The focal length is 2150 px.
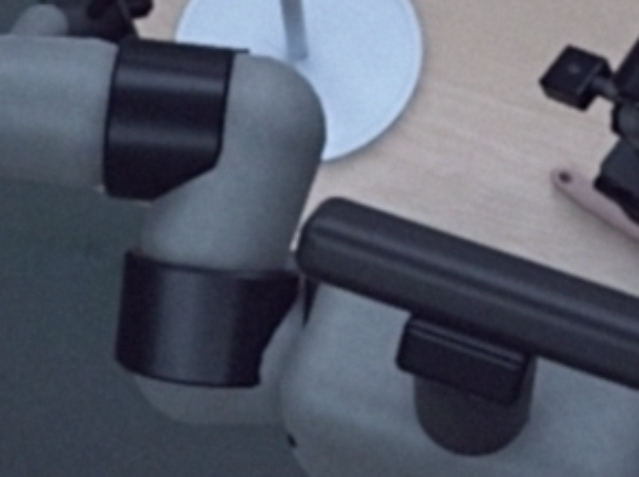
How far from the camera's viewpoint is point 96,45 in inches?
44.78

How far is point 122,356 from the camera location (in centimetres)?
114.5

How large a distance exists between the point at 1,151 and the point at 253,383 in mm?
180

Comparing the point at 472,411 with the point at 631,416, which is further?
the point at 631,416

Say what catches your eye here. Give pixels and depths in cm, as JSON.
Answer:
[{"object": "white hook stand", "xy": [326, 12], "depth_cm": 185.6}]

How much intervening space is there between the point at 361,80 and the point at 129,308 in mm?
723

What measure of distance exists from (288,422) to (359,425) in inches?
1.99

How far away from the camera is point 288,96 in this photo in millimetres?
1121

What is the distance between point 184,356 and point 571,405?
20.1cm

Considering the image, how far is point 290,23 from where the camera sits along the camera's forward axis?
1778 mm

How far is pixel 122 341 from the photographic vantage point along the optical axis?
45.13 inches

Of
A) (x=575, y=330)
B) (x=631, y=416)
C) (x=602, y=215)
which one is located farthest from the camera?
(x=602, y=215)

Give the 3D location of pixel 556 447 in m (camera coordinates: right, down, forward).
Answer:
(0.119, 0.105, 1.082)

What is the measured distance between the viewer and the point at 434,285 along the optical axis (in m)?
0.969

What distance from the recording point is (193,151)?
1.112 m

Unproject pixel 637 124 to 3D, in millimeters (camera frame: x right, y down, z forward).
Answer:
(213, -76, 1433)

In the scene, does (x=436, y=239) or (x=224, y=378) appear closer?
(x=436, y=239)

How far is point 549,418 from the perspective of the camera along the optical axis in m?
1.088
